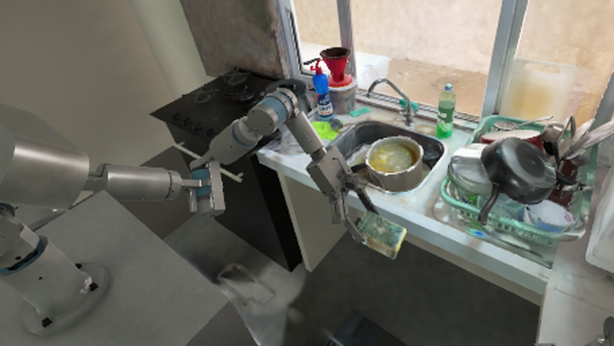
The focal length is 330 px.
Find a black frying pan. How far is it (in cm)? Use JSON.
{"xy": [522, 168], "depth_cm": 89.7}
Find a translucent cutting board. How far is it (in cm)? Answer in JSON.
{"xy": [553, 97], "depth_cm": 112.5}
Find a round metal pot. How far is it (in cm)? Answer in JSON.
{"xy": [390, 166], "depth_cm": 128.7}
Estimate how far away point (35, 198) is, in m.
0.209
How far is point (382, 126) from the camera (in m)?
1.471
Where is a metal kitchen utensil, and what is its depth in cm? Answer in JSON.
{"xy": [609, 130], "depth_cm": 91.0}
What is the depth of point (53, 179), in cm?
21.2
